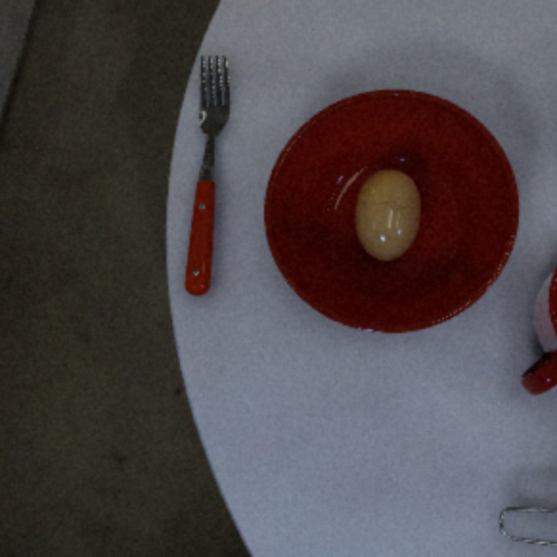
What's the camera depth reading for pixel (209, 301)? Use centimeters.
45.4cm

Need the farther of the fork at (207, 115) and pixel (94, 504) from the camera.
pixel (94, 504)

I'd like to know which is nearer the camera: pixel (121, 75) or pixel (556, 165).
pixel (556, 165)

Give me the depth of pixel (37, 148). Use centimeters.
140.3cm

